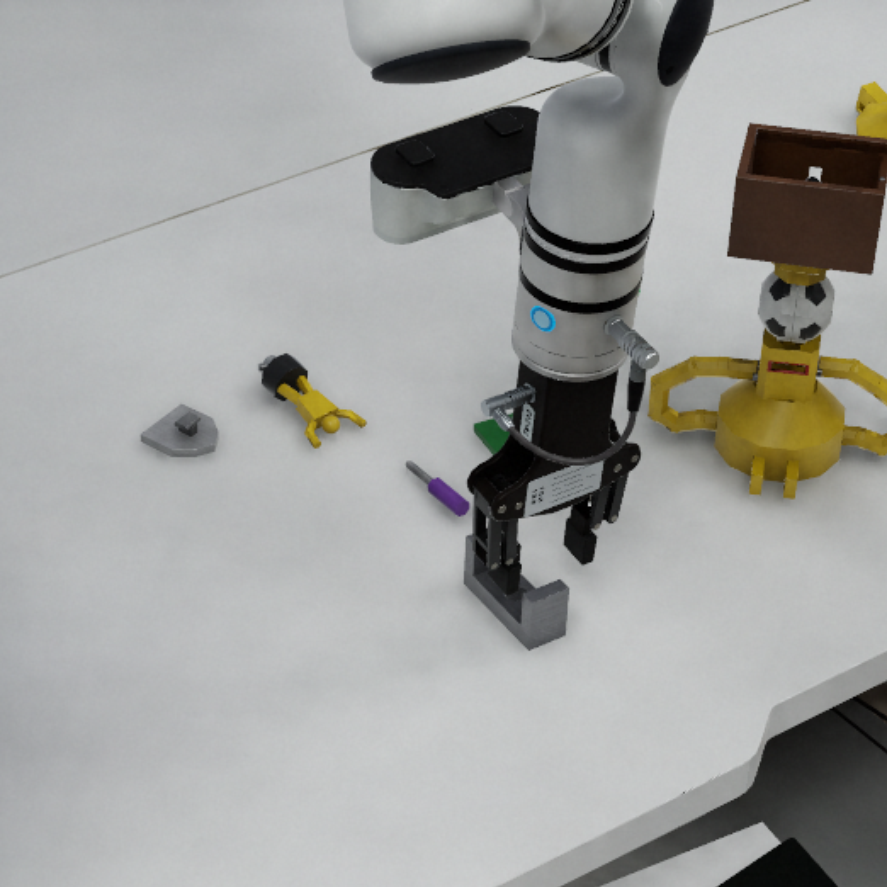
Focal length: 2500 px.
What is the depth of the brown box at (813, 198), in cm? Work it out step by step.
Real size: about 7.8 cm
Edges: (734, 188), (883, 207)
Size in the image = sqrt((883 - 734)^2 + (207 - 188)^2) = 150 px
Depth = focal length * real size / size in the image = 2500 * 7.8 / 150 = 130.0 cm
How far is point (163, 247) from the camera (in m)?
1.625
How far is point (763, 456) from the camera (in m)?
1.426
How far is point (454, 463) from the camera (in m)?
1.452
